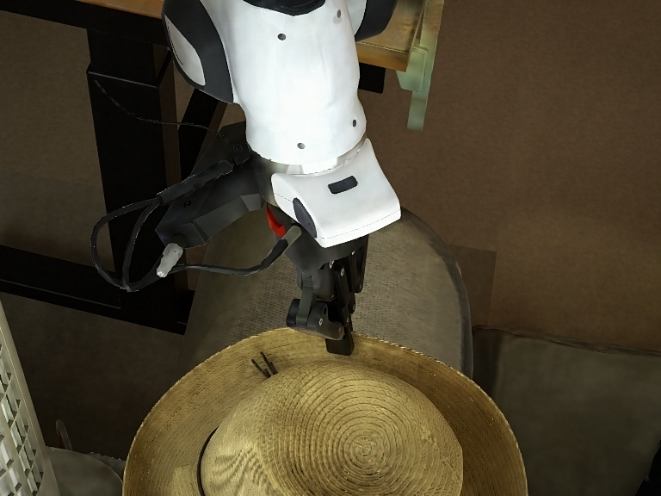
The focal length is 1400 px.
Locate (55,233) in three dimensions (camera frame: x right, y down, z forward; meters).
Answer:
(-0.428, -0.022, 2.181)

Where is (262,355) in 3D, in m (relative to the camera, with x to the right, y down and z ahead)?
(-0.056, 0.089, 1.161)

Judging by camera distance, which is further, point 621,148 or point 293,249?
point 621,148

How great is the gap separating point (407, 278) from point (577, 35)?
1192 millimetres

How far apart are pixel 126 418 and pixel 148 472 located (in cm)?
90.4

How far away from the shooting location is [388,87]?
236.9cm

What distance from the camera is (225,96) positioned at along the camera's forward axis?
1005mm

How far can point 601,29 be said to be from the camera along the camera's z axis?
2.46 meters

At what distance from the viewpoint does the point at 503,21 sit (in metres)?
2.46

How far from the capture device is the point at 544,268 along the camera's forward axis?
7.153 feet

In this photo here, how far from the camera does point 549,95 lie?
7.785 feet

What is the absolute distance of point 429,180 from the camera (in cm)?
226.5

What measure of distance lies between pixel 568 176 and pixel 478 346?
2.579ft

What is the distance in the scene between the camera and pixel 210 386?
1.17m

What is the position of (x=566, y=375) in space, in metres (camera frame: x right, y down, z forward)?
(0.260, 0.141, 1.540)

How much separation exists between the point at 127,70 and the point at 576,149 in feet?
3.25

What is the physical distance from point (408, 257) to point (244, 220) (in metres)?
0.17

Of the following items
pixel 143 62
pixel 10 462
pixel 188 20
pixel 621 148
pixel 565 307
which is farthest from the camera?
pixel 621 148

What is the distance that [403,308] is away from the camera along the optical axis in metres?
1.36

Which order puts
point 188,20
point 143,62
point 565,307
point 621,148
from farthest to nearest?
point 621,148, point 565,307, point 143,62, point 188,20

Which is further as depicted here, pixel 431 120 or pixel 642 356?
pixel 431 120

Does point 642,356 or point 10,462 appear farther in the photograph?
point 642,356

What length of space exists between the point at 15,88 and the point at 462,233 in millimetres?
784
